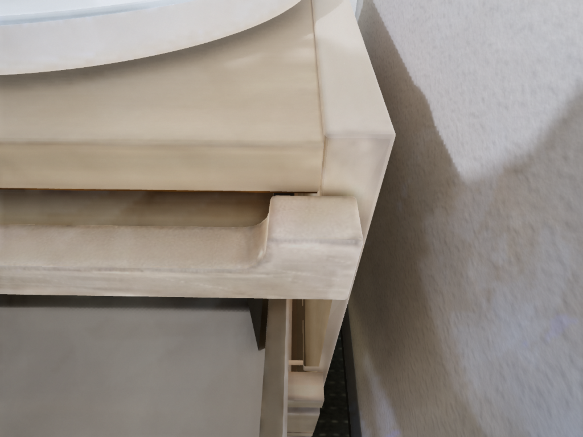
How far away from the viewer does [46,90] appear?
108mm

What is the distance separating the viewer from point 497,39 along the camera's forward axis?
0.200 meters

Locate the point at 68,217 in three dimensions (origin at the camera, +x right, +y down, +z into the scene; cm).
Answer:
(-8.4, 0.0, 12.0)

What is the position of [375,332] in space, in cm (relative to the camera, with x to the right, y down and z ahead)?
(12.5, 17.1, 48.0)

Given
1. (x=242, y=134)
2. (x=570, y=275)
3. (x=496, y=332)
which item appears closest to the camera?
(x=242, y=134)

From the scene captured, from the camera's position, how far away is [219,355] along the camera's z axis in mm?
219

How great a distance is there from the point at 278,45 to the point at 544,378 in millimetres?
201

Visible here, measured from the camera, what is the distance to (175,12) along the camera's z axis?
105 mm

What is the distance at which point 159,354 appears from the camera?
0.219 metres

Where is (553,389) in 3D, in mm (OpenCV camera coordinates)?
(125, 81, 153)

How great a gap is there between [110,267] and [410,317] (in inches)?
12.33

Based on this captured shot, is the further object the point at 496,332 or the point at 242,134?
the point at 496,332

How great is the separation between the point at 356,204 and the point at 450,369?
0.729 feet

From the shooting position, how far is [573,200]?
0.472 ft

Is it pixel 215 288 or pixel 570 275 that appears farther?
pixel 570 275

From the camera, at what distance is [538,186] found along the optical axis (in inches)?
6.48

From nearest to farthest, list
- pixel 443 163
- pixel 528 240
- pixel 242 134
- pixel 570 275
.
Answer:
pixel 242 134
pixel 570 275
pixel 528 240
pixel 443 163

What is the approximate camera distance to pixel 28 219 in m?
0.119

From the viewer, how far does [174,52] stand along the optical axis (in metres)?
0.129

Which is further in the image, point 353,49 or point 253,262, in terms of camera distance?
point 353,49

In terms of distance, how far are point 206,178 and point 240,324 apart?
0.163 metres

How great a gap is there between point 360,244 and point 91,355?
8.66 inches

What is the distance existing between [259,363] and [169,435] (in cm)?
6.4
